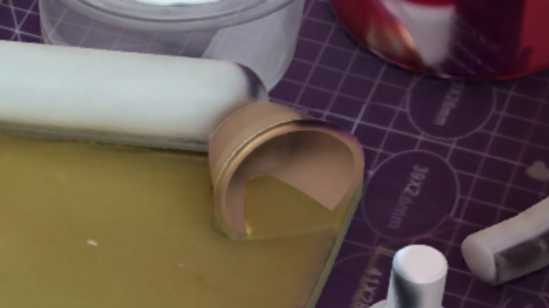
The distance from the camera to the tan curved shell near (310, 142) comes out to 83 centimeters.
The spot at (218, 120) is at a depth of 82 centimeters.
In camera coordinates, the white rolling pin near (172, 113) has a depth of 83 centimeters.
